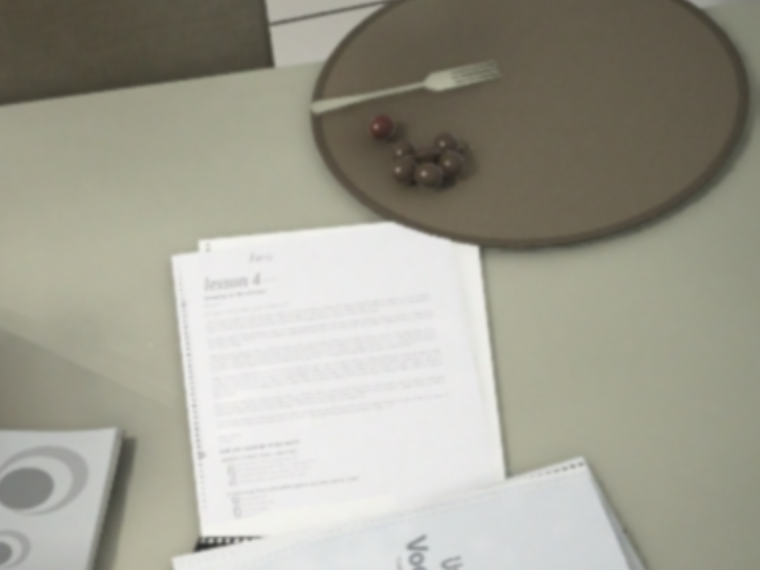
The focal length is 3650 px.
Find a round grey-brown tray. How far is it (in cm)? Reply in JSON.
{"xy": [633, 103], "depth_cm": 284.0}
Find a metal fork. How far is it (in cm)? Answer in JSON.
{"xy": [325, 107], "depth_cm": 286.9}
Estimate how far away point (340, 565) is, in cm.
251.0
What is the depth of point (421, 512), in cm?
254.4
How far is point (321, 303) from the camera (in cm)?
271.0
